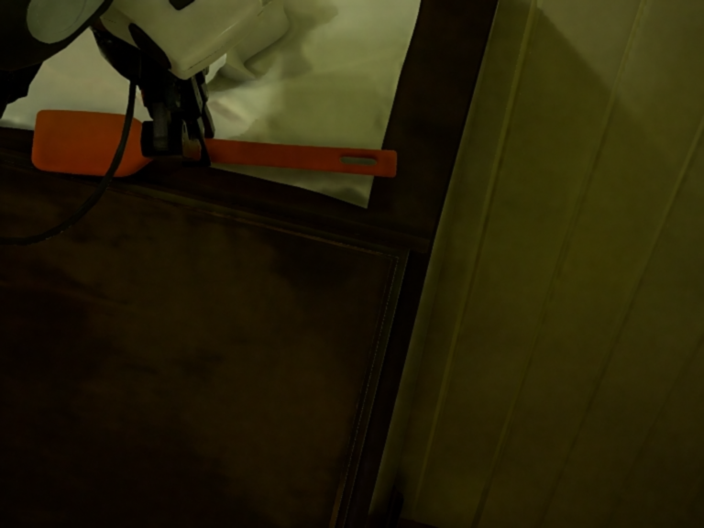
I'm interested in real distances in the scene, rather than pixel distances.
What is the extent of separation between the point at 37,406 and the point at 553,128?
548 mm

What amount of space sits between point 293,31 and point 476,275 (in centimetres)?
48.8

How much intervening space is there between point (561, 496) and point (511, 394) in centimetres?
24.5

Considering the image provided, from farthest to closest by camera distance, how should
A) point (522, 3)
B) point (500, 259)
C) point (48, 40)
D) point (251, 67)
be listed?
point (500, 259) → point (522, 3) → point (251, 67) → point (48, 40)

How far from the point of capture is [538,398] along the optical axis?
1655 mm

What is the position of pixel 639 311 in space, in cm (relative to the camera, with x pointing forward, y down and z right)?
(146.9, 5.1, 30.8)

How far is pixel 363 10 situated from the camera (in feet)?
3.60

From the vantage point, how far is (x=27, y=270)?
100.1 centimetres

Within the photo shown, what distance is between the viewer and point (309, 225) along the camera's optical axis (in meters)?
0.98

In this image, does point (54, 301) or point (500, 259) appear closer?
point (54, 301)

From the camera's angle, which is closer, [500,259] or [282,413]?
[282,413]

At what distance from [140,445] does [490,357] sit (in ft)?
2.23

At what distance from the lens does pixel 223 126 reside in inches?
40.12

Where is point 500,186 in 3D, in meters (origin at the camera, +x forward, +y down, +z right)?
(1.362, -0.077, 0.148)

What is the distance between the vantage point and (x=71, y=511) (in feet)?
3.36

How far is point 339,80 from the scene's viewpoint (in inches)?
41.48

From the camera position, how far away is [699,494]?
1.74 meters

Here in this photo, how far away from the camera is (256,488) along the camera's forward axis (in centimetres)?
100.4

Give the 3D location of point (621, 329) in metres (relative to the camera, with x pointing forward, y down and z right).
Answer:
(1.505, 0.072, 0.296)

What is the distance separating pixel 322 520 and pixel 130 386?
171 mm

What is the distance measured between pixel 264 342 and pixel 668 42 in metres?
0.45

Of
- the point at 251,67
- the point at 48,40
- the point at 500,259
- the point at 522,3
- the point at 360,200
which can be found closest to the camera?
the point at 48,40
